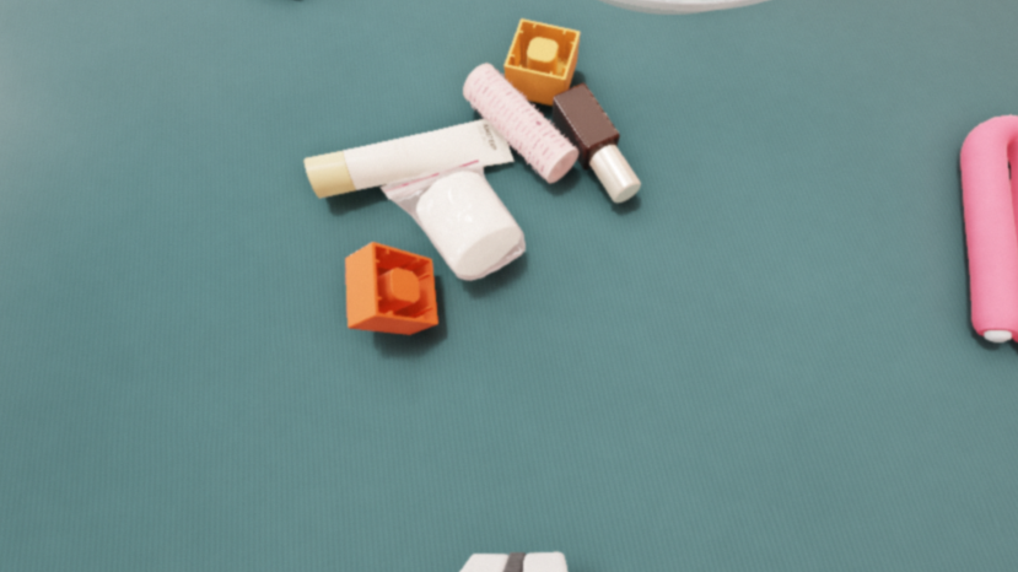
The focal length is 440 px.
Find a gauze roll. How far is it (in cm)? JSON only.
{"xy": [481, 227], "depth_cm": 18.3}
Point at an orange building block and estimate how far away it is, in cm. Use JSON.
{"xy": [389, 305], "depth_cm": 18.8}
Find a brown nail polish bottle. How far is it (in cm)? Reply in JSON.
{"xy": [583, 130], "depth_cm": 21.7}
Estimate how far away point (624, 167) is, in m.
0.21
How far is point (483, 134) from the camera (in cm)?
23.1
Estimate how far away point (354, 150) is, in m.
0.21
